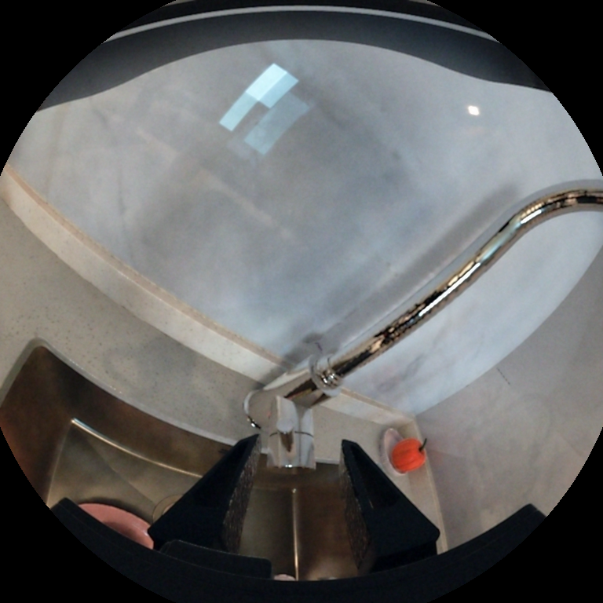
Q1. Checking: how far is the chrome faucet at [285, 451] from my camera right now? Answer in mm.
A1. 126 mm

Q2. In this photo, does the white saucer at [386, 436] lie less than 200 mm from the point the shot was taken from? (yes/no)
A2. no

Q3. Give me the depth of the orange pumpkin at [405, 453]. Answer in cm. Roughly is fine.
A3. 30 cm

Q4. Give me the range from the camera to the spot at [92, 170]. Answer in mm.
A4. 111 mm

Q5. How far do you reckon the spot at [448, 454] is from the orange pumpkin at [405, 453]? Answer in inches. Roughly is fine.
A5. 4 in

